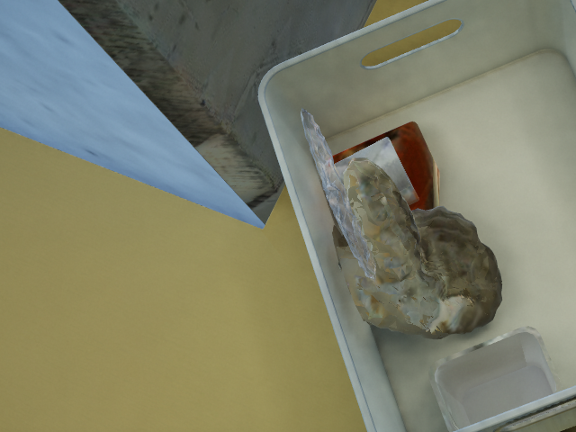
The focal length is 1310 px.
[request] Camera-to-point at (418,431) range?
[reply] Maybe 1.21 m.
[request] What's the distance from my viewpoint to the point at (327,99)?
[reply] It's about 1.27 m away.
[request] Is the point at (529,134) nearer than 0.5 m to the camera or not? (yes/no)
[reply] no
[request] From this vantage point, how far off is the point at (410,173)?
[reply] Around 1.26 m.
